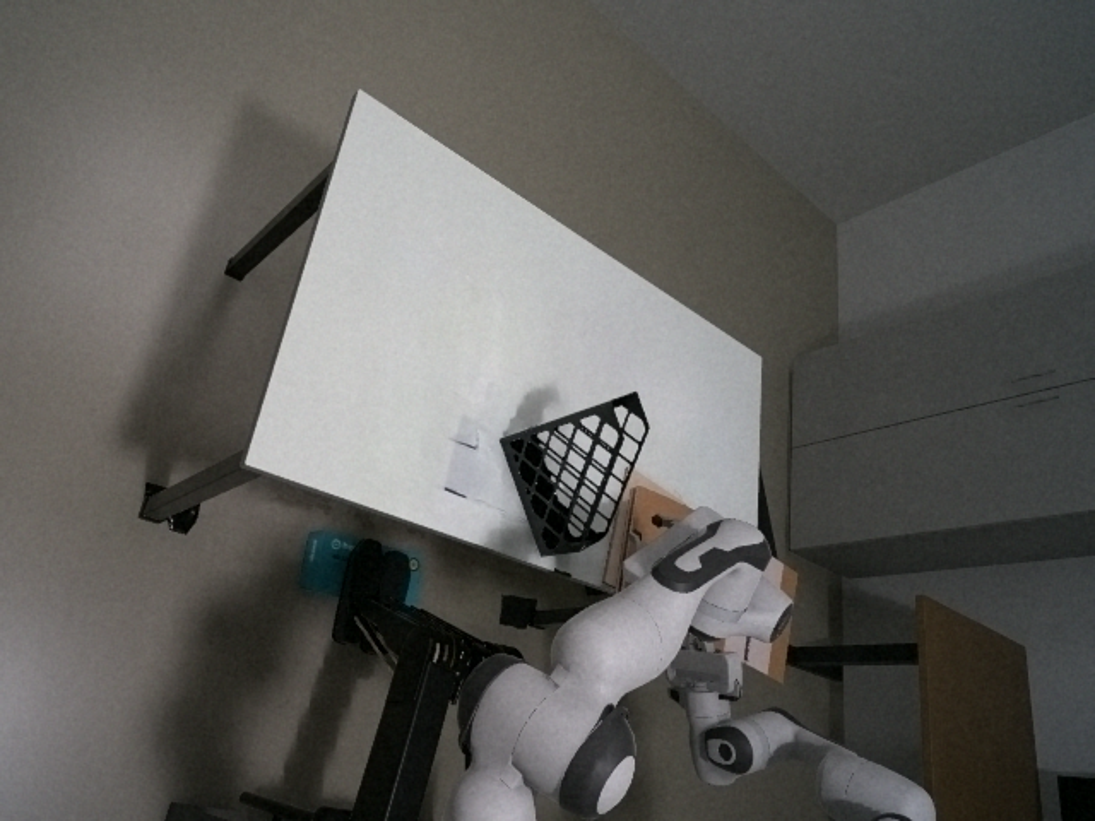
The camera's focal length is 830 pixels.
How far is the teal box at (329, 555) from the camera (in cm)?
200.8
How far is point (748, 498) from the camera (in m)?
2.058
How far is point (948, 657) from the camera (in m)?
2.575
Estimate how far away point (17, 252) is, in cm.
177.7
